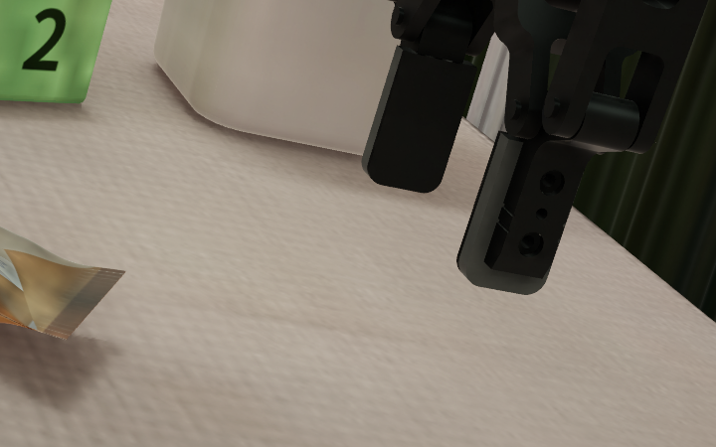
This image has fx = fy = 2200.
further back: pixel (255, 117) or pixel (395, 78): Pixel (255, 117).
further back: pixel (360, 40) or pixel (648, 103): Pixel (360, 40).
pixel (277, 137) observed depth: 43.7 in.
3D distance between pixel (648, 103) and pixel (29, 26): 22.3 in.
